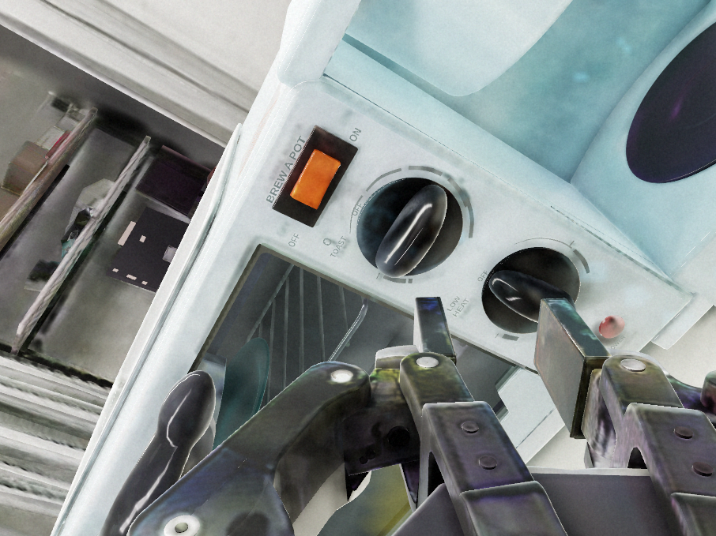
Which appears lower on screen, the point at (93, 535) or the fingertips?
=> In the frame, the point at (93, 535) appears lower than the fingertips.
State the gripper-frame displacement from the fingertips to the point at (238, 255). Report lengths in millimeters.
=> The move is 80 mm to the left, 8 mm up and 39 mm forward.
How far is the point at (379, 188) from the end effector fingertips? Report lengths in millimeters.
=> About 60 mm.
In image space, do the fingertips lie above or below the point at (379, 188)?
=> The fingertips appear below the point at (379, 188) in the photo.
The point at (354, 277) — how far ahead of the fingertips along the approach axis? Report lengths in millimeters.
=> The point at (354, 277): 45 mm.
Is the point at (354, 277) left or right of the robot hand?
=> Going by the photo, left.
